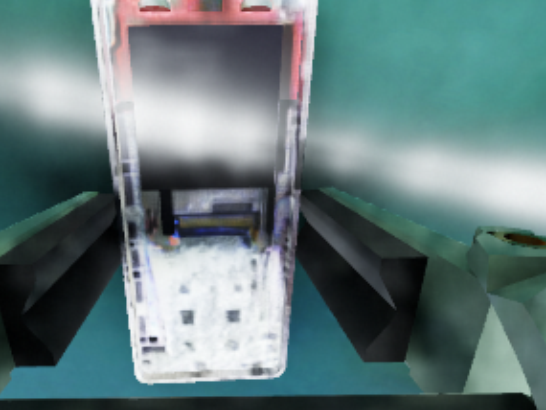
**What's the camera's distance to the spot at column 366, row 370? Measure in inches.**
6 inches

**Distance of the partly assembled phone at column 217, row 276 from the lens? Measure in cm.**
10 centimetres

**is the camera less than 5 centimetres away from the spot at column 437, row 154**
no

